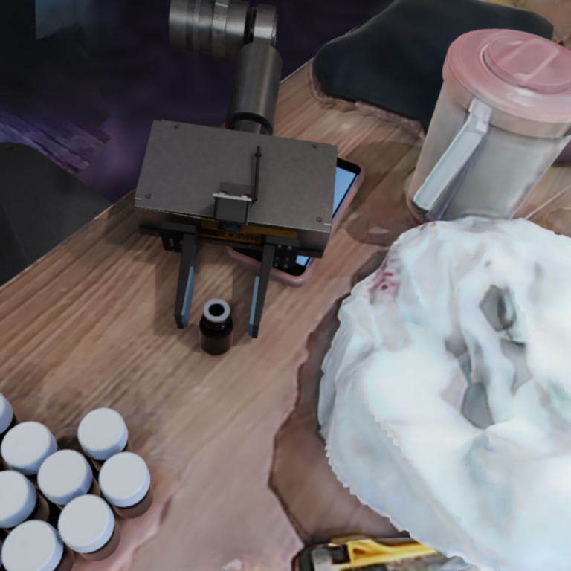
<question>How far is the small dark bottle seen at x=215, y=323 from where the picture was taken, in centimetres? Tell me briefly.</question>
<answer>The camera is 37.4 cm from the small dark bottle seen at x=215, y=323.</answer>
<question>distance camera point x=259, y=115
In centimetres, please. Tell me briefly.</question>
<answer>44.9 cm, roughly.</answer>
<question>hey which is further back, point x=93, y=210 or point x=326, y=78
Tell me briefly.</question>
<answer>Point x=93, y=210, I'd say.</answer>
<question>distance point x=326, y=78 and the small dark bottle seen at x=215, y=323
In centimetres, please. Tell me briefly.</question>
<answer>Approximately 34.7 cm.</answer>
